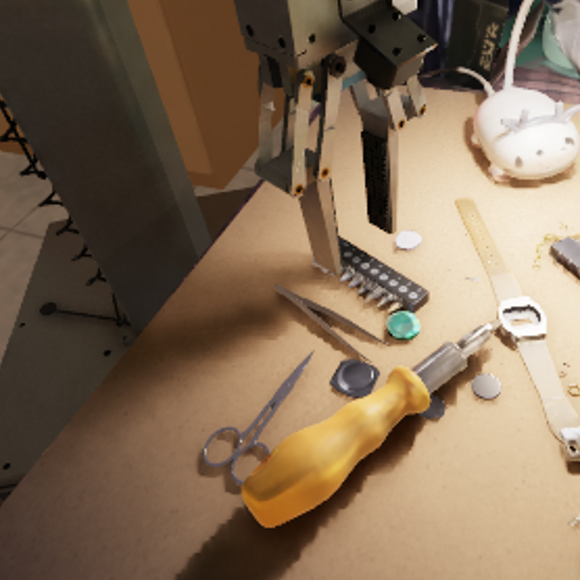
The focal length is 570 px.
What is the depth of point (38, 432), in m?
0.801
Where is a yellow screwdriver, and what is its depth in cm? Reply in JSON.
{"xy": [311, 468], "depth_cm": 26.7}
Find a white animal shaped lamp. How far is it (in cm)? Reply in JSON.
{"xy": [539, 142], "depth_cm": 42.1}
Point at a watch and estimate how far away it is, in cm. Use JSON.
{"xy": [524, 334], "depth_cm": 33.8}
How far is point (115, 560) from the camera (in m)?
0.279
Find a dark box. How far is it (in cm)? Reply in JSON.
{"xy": [482, 7], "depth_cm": 53.2}
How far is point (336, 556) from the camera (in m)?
0.269
